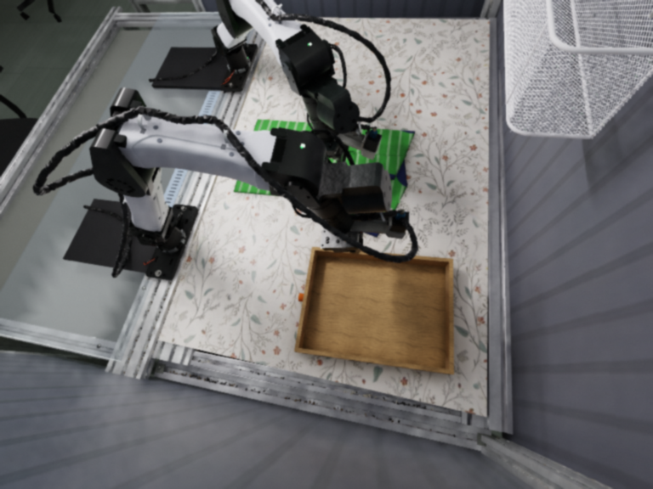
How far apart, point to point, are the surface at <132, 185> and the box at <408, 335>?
55.2 cm

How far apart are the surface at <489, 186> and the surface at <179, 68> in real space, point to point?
102.2 cm

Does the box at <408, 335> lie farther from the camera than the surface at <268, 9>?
yes

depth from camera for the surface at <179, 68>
104.5 cm

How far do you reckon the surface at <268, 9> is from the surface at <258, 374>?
69.2 cm

